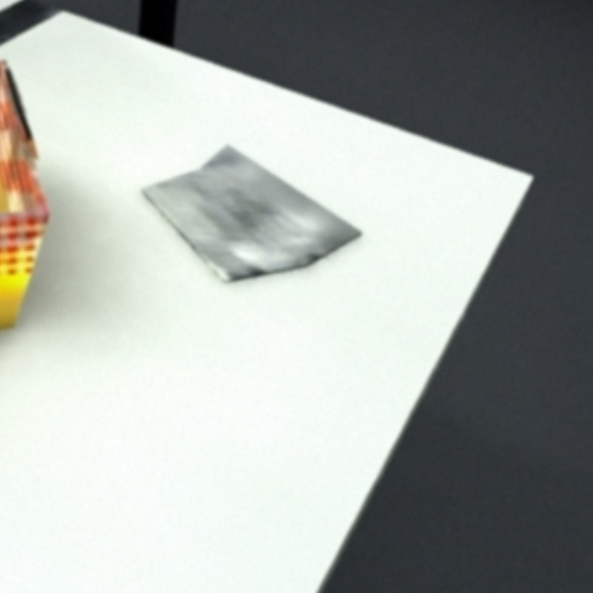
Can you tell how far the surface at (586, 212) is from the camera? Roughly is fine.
86 in

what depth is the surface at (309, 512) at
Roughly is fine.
19 in

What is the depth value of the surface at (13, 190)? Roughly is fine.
21 in

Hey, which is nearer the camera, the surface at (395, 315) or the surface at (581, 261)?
the surface at (395, 315)

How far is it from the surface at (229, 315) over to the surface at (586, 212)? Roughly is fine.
70 in

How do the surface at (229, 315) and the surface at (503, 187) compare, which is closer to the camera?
the surface at (229, 315)

